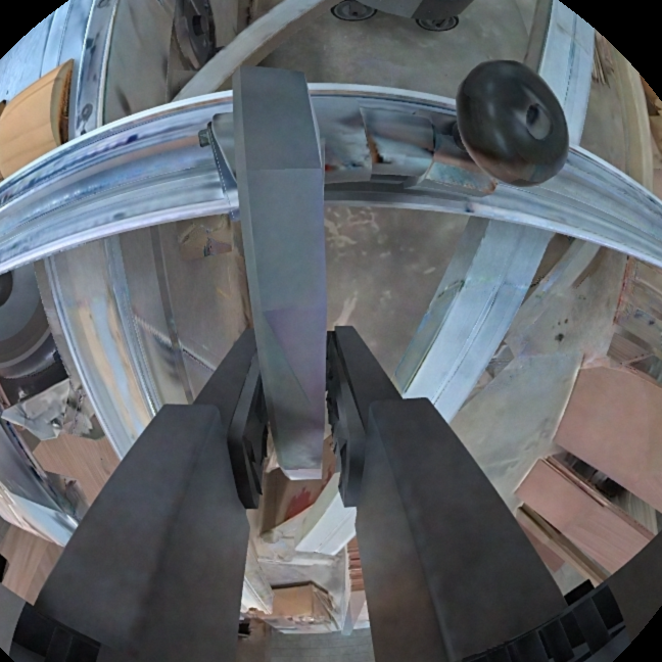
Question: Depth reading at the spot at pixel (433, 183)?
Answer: About 5.0 inches

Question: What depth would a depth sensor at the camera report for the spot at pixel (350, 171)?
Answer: About 4.6 inches

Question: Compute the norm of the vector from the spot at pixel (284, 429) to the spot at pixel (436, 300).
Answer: About 10.7 inches

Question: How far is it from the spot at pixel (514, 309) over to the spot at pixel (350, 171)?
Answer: About 9.3 inches

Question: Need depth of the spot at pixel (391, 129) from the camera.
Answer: About 4.1 inches

